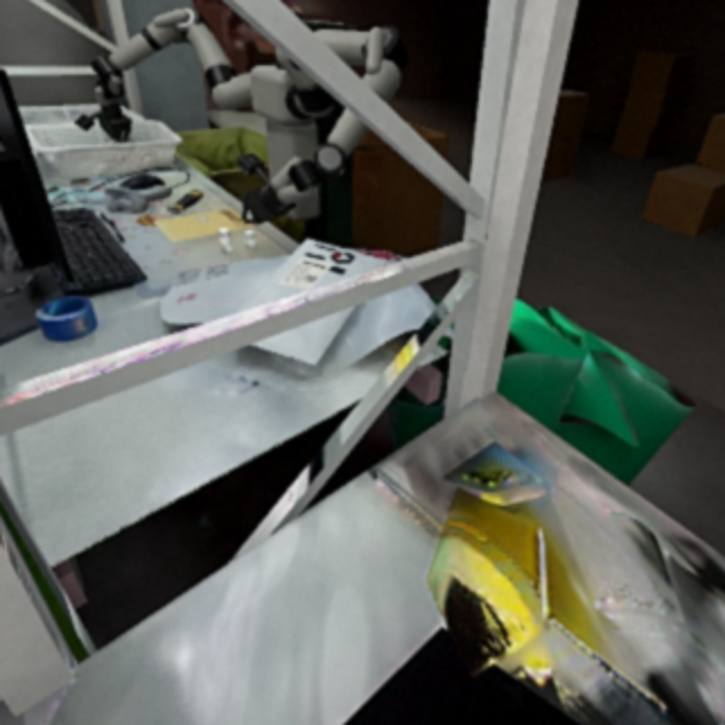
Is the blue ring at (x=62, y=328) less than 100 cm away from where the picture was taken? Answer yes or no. yes
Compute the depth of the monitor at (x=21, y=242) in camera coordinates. 85.2 cm
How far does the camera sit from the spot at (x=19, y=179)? 79.6 cm
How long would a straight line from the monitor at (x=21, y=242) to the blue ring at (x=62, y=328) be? 16.9 cm
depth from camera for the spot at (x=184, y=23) 131.7 cm
